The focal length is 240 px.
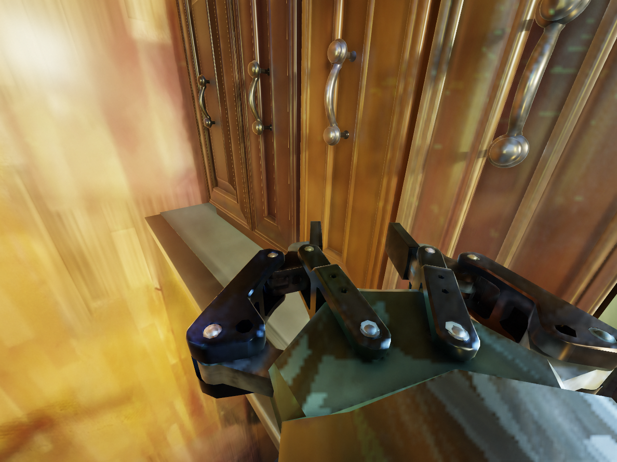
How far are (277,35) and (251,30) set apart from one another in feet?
0.23

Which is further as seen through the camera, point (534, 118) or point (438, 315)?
point (534, 118)

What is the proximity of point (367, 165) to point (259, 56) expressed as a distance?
25.4 centimetres

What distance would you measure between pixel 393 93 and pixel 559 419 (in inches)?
9.70

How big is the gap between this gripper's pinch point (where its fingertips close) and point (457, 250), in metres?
0.12

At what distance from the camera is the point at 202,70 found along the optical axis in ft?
1.64

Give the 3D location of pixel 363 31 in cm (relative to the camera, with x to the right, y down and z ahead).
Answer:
(5.4, -19.7, 23.4)

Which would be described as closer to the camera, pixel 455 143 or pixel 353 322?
pixel 353 322

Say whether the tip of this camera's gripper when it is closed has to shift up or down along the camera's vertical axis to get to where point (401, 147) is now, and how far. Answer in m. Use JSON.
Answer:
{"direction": "up", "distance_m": 0.082}

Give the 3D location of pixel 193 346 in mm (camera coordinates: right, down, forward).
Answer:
(-34, 34, 71)

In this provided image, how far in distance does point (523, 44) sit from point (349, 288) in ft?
0.66

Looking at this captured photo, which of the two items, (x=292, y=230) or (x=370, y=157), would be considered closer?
(x=370, y=157)

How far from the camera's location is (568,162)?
0.15 m

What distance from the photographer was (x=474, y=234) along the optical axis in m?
0.21

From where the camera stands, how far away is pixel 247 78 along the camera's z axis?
0.39m

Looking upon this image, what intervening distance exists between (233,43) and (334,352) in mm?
487

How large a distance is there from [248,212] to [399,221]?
0.35 m

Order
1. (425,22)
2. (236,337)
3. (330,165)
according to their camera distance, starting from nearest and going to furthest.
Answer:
(236,337), (425,22), (330,165)

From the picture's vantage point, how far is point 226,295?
3.48 inches

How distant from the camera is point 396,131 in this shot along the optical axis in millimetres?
228

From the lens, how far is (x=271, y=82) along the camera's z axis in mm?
343

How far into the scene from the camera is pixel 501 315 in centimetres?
10.1

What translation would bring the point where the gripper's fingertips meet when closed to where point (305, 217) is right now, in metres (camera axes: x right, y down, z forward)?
(-0.036, -0.022, 0.202)

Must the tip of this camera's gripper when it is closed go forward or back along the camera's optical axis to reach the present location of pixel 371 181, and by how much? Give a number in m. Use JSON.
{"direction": "forward", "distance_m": 0.093}

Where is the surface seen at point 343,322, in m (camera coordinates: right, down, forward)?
(0.011, 0.029, 0.075)

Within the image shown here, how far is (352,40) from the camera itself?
24.5cm

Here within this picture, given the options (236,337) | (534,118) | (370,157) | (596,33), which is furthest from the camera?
(370,157)
